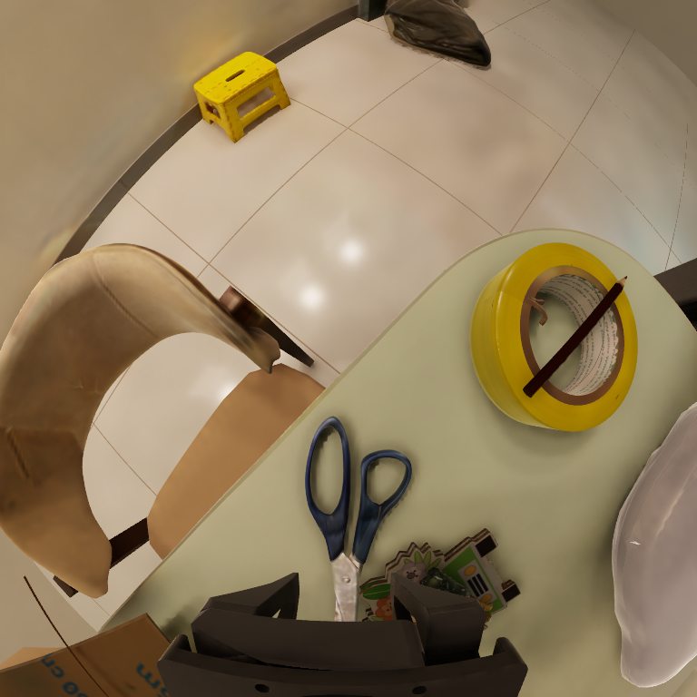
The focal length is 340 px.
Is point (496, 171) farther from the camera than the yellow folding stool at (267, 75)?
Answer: Yes.
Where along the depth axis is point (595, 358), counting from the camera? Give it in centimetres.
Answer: It's 19.6 centimetres away.
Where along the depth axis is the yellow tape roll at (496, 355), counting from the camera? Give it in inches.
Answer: The camera is 6.9 inches from the yellow tape roll at (496, 355).
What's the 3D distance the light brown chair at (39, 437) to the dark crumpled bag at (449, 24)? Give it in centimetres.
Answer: 192.5 centimetres or so.
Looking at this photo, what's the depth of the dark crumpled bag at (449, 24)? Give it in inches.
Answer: It's roughly 39.2 inches from the lens.
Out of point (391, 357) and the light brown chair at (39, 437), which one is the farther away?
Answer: The light brown chair at (39, 437) is the farther one.
